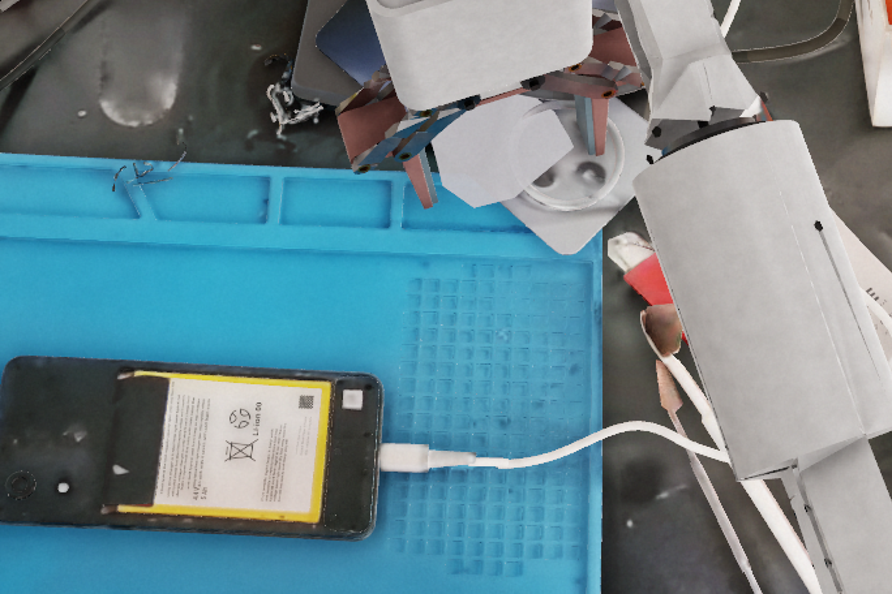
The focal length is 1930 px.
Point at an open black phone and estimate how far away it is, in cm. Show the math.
Location: (221, 472)
Opposite edges: (232, 535), (240, 366)
Apparent size = sqrt((240 - 232)**2 + (535 - 366)**2) = 169 px
Actual size ~ 7.7 cm
Depth = focal length * actual size / apparent size = 1930 * 7.7 / 169 = 87.9 cm
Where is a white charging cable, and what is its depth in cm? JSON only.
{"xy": [633, 425], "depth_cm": 82.5}
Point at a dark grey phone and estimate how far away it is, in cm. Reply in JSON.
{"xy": [330, 86], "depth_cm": 92.2}
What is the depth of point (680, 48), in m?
0.57
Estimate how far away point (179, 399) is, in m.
0.85
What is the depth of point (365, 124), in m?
0.83
